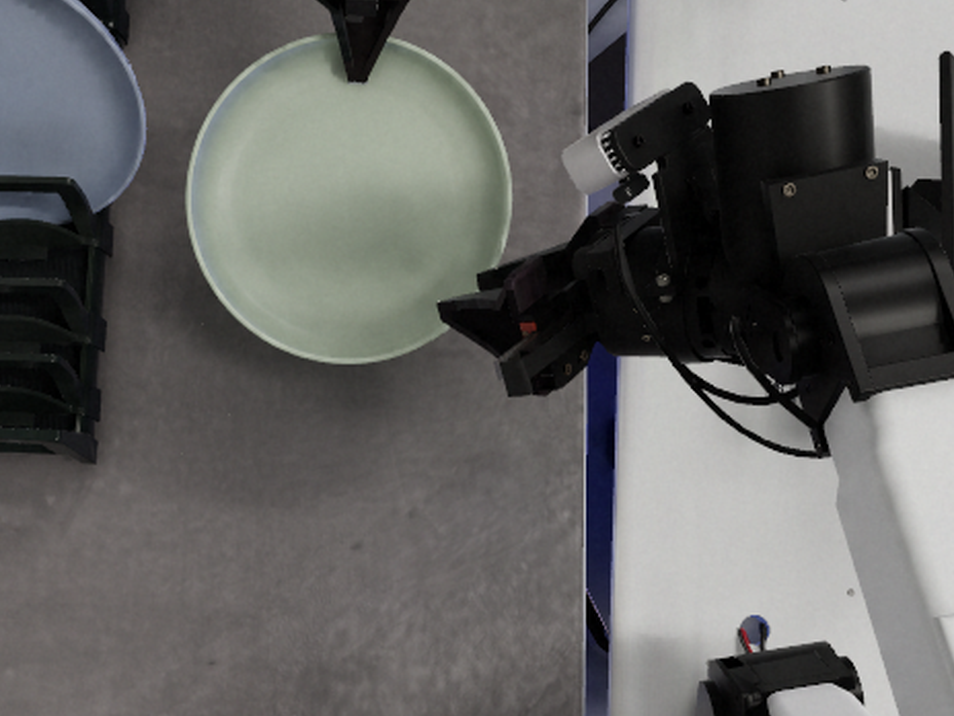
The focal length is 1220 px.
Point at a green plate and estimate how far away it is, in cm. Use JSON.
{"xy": [307, 182], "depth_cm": 75.9}
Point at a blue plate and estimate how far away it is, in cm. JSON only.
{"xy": [7, 87], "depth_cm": 79.6}
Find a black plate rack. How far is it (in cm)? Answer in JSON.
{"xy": [38, 305], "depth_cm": 84.6}
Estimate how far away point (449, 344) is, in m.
0.838
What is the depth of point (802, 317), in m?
0.436
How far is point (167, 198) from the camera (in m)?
0.863
